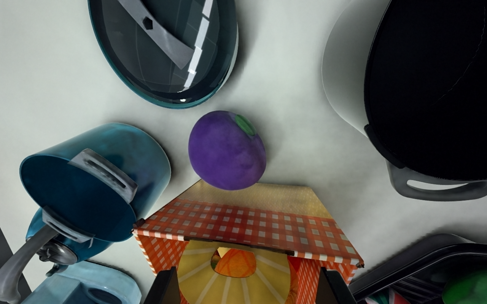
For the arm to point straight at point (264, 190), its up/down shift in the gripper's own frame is 0.020m down.
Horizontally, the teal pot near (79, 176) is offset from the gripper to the left.
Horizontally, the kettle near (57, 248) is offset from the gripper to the left.
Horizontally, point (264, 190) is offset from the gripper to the right.
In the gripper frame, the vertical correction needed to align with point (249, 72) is 0.107m up.
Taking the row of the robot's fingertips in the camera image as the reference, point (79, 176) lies above it.
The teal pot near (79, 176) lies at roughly 0.213m from the camera.
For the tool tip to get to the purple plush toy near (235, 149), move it 0.009m to the left, 0.044m up and 0.068m forward.
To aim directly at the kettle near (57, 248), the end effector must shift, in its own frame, down.
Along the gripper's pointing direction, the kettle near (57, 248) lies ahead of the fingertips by 0.126m.
